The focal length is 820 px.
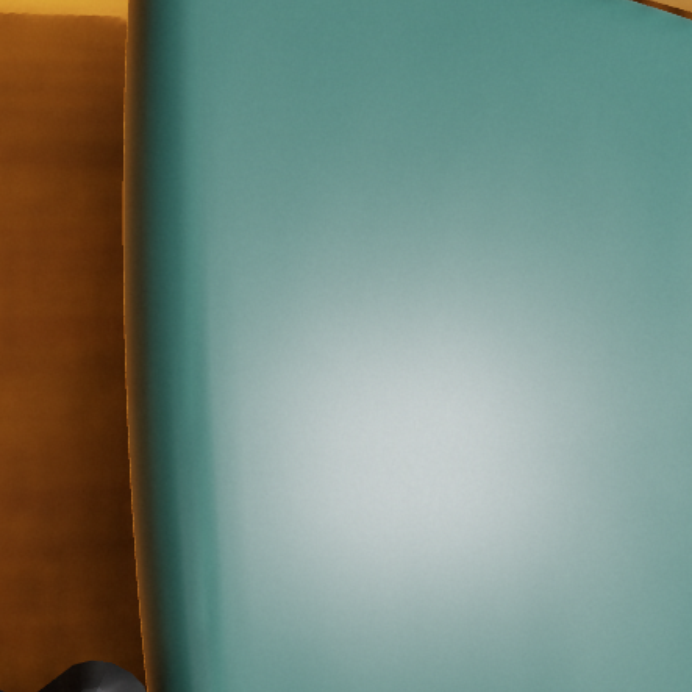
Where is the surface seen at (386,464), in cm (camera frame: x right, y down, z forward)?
(0.5, 1.4, 9.5)

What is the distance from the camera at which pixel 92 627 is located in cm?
12.0

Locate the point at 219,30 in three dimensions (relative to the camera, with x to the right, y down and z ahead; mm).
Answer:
(-15, -36, 89)

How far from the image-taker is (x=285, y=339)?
0.090 meters

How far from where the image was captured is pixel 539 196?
10.7 centimetres

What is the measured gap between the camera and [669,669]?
0.369 ft

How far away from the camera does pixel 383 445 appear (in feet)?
0.310

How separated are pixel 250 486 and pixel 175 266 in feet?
0.082

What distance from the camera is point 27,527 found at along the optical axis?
0.389ft

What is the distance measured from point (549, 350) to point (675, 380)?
0.082 ft

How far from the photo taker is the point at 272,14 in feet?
0.302

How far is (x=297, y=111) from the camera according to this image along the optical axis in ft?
0.304

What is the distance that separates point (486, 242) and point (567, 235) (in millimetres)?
14

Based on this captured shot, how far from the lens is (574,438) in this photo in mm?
106

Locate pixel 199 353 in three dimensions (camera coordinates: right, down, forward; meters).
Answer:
(-0.016, 0.001, 0.086)
